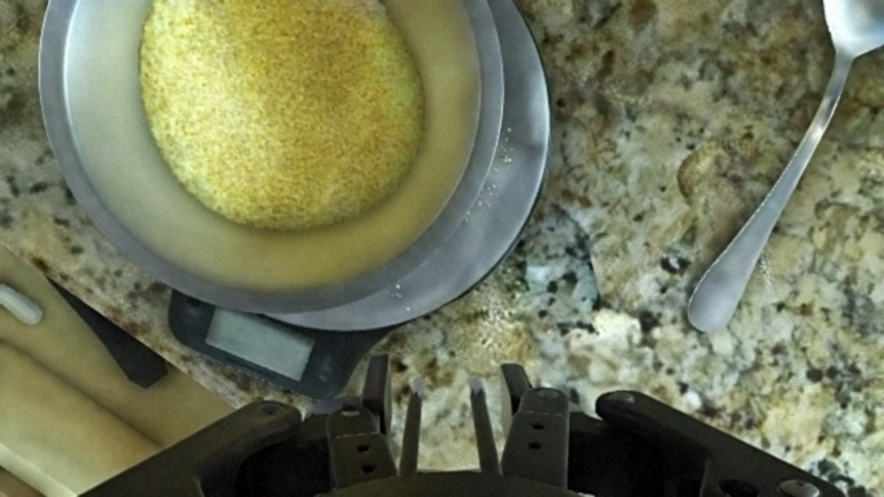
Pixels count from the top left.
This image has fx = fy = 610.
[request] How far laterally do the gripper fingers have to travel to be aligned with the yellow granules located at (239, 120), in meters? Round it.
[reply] About 0.07 m left.
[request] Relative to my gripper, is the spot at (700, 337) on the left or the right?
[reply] From what I can see, right.
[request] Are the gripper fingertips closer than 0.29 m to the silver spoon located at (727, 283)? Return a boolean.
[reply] True
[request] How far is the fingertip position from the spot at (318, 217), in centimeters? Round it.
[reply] Around 8 cm to the spot at (318, 217).
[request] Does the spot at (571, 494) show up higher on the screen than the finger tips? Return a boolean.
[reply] False.
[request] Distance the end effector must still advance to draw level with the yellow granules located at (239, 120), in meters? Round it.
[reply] Approximately 0.02 m.
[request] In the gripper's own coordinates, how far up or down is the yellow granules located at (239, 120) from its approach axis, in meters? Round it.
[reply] You'd move 0.09 m up.
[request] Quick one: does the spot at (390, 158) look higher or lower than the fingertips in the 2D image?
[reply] In the 2D image, the spot at (390, 158) appears higher than the fingertips.
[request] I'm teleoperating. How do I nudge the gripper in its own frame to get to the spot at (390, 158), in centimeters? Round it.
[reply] Shift 2 cm left, 8 cm up and 3 cm forward.
